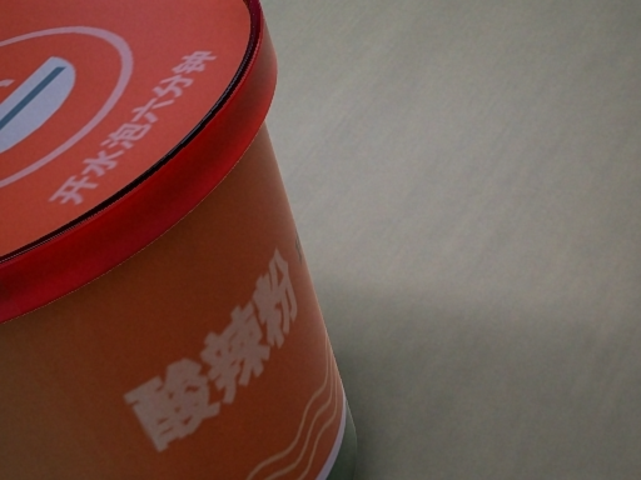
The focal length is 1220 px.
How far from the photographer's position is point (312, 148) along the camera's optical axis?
0.395 meters

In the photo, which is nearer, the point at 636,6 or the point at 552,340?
the point at 552,340

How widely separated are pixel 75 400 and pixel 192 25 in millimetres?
74

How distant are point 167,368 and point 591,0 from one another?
250mm

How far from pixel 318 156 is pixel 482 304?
0.097m

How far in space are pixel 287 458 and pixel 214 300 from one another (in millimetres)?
48

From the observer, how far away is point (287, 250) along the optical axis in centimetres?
24.1

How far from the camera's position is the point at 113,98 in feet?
0.721

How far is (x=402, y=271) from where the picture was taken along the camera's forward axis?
0.333 meters

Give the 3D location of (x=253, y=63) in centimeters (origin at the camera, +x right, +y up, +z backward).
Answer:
(-1.2, 3.1, -21.1)

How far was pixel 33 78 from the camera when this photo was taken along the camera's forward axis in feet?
0.775

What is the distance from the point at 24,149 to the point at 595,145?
7.41 inches

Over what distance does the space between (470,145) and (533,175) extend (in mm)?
28

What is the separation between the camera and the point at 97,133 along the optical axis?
8.33 inches

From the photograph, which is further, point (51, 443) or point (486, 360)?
point (486, 360)

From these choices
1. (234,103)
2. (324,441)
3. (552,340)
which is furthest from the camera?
(552,340)

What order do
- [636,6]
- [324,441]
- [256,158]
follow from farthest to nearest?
1. [636,6]
2. [324,441]
3. [256,158]

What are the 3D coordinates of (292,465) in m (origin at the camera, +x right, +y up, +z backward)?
(-0.006, -0.047, -0.253)

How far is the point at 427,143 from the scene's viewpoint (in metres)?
0.377

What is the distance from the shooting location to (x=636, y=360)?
0.929 feet

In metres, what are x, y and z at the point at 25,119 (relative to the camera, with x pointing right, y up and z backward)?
(-0.054, 0.022, -0.224)

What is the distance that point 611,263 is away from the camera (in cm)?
31.1

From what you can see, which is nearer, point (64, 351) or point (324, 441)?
point (64, 351)
